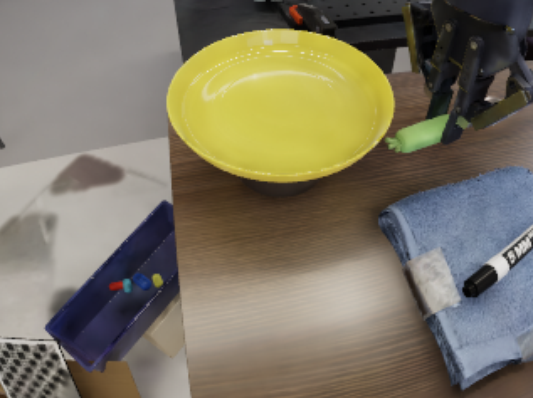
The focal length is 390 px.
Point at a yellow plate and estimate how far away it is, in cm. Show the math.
Pixel: (305, 109)
Opposite edges: (166, 106), (393, 106)
Size in pixels = 393 - 166 = 227 px
Physical size ≈ 18.4 cm
Distance from the camera = focal length · physical size / size in pixels = 390 · 18.4 / 227 = 31.6 cm
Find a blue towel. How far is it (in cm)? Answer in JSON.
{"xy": [468, 230], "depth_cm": 27.4}
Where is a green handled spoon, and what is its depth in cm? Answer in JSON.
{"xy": [429, 131], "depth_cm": 29.5}
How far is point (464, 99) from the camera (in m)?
0.26
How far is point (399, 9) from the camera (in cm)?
47.7
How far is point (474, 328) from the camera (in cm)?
22.5
